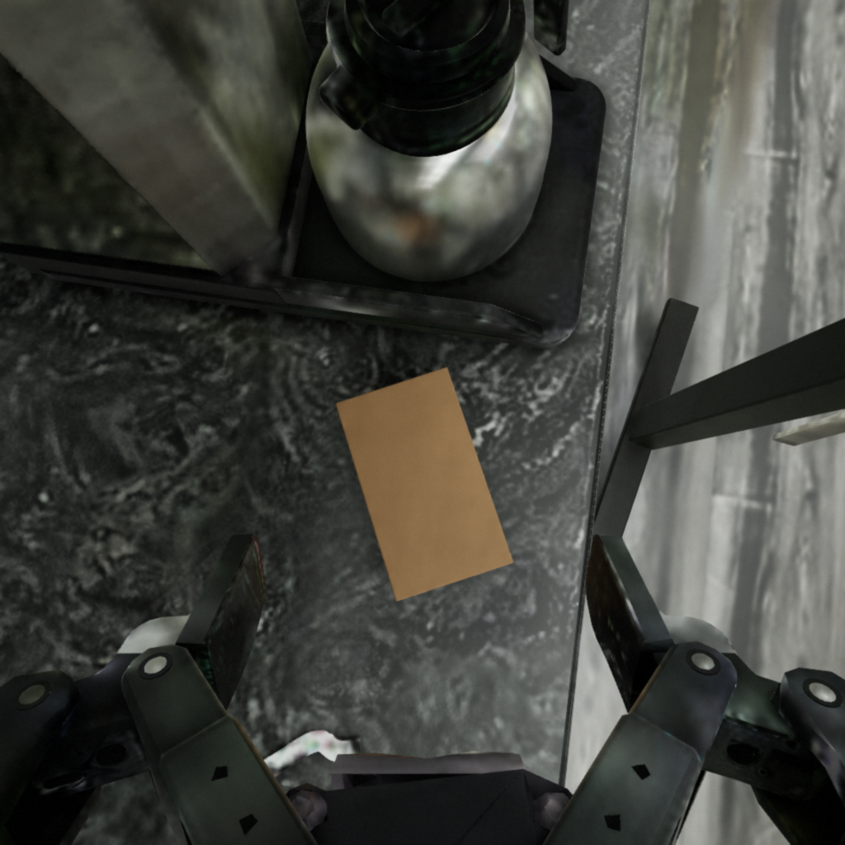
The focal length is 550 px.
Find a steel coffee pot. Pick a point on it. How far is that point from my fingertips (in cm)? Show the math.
Where the fingertips would meet: at (426, 534), depth ≈ 16.0 cm
Steel coffee pot: at (406, 171), depth ≈ 32.2 cm
Forward = object depth − fingertip depth = 32.2 − 16.0 = 16.2 cm
Right of the fingertips ≈ -1.0 cm
Down from the fingertips ≈ -17.9 cm
Distance = √(forward² + right² + down²) = √(16.2² + (-1.0)² + (-17.9)²) = 24.2 cm
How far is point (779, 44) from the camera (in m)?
1.41
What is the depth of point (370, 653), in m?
0.41
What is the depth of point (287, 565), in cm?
42.2
